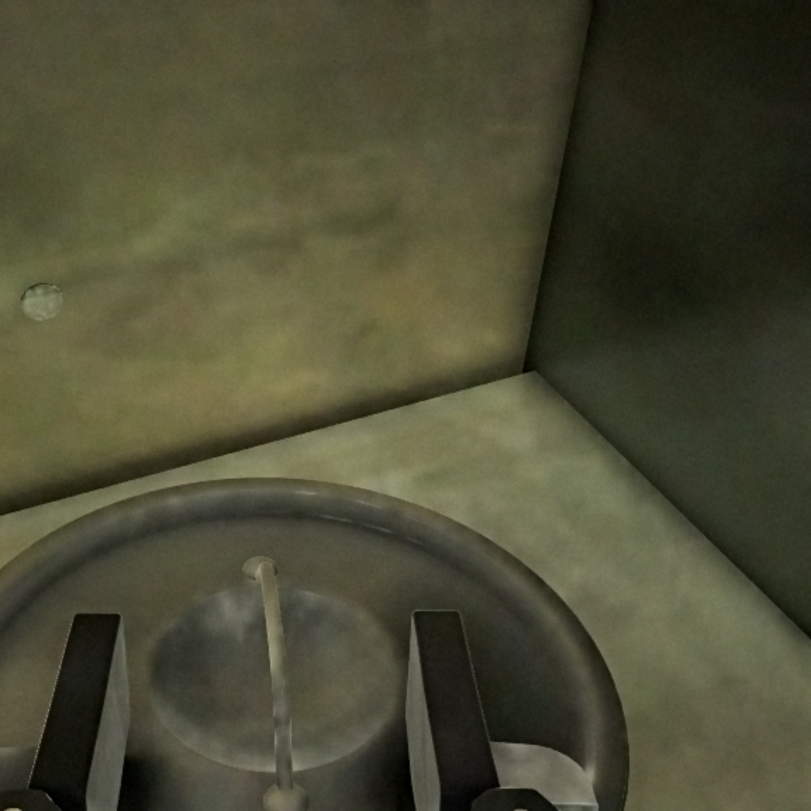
TCP to pixel (61, 459) along tool axis:
13.9 centimeters
remaining stroke from the gripper tips to pixel (668, 131):
14.4 centimeters
in-plane offset from the gripper's centerline to pixel (668, 131):
right: 10.5 centimeters and up: 5.7 centimeters
